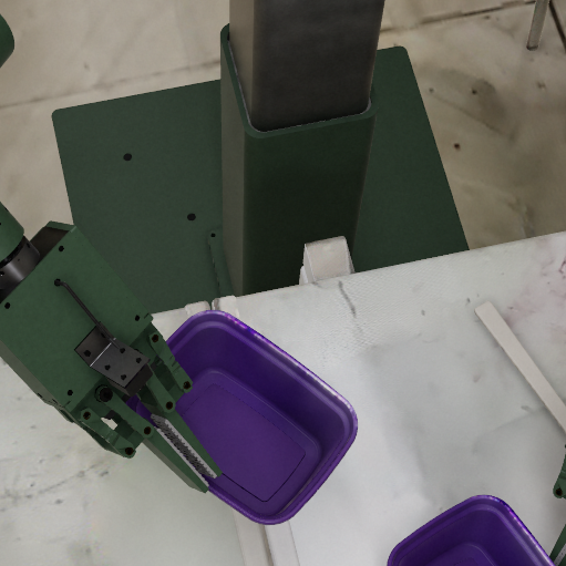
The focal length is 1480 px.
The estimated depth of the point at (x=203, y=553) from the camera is 4.4 ft.
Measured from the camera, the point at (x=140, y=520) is 4.4 ft away.
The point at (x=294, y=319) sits 4.7 ft from the camera.
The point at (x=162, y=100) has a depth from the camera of 7.2 ft.
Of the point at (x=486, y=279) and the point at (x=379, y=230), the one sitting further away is the point at (x=379, y=230).
